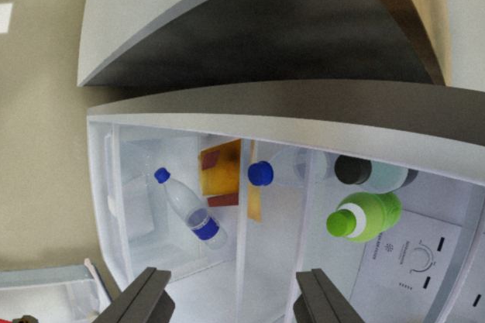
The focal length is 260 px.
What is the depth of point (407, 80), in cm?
37.2
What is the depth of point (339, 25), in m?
0.194
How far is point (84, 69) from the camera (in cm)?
49.9
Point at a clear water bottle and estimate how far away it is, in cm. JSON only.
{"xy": [176, 197], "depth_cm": 58.8}
